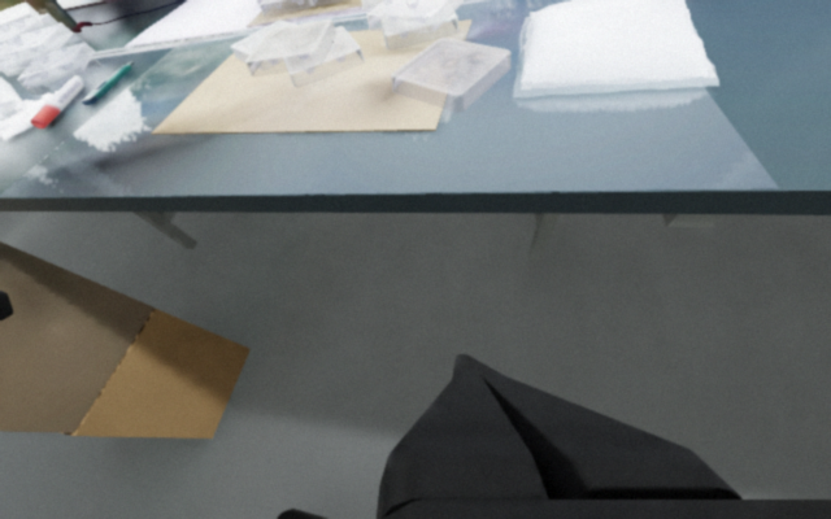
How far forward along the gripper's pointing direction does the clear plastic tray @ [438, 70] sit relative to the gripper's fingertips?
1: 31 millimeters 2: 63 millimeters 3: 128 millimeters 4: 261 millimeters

4

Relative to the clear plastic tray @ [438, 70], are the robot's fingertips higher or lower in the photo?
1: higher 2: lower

2

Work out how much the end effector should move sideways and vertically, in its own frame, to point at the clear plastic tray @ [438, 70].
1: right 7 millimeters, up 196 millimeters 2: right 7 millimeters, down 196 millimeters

1

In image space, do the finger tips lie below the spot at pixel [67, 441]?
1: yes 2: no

2

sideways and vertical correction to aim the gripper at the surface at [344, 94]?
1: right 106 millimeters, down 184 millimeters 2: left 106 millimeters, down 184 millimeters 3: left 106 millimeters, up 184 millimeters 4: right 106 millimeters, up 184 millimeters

3

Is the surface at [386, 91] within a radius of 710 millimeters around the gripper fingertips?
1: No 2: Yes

2

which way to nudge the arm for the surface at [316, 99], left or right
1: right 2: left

2

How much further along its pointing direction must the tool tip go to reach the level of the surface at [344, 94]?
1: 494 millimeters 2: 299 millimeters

2

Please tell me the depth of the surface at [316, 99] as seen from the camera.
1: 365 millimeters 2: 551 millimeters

1

